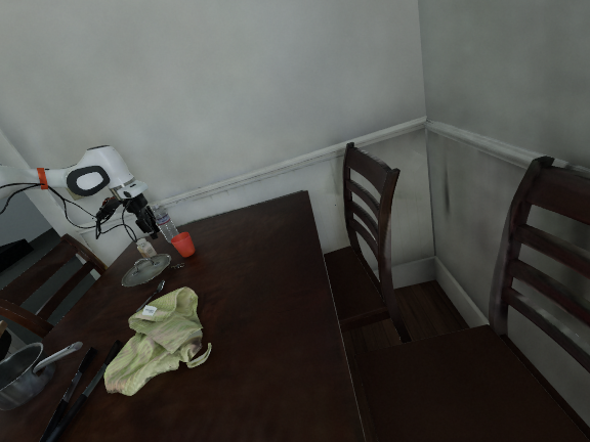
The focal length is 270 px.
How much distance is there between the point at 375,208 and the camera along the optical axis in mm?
920

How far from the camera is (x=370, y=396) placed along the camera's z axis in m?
0.75

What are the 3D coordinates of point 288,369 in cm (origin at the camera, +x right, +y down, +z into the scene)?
(-1.6, 30.4, 55.6)

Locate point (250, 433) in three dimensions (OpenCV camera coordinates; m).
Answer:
(-0.080, 0.370, 0.472)

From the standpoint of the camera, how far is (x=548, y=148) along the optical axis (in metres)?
0.65

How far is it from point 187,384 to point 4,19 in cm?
150.1

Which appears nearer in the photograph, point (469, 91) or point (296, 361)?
point (296, 361)

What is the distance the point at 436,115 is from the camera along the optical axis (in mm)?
1127

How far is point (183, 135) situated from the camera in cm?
122.4

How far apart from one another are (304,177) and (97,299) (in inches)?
39.58

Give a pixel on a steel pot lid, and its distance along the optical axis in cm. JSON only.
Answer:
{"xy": [139, 271], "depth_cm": 101.9}

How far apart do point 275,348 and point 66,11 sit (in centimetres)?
141.8

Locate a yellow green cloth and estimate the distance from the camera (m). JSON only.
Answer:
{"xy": [158, 325], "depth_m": 0.700}

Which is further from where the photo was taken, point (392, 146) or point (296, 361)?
point (392, 146)

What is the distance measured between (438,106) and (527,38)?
46.8 cm

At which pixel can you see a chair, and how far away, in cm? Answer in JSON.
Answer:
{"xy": [377, 296], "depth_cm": 104.4}

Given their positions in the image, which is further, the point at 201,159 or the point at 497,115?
the point at 201,159

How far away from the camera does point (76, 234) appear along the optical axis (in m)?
1.43

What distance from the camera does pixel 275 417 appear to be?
1.586 feet

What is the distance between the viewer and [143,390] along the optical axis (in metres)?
0.60
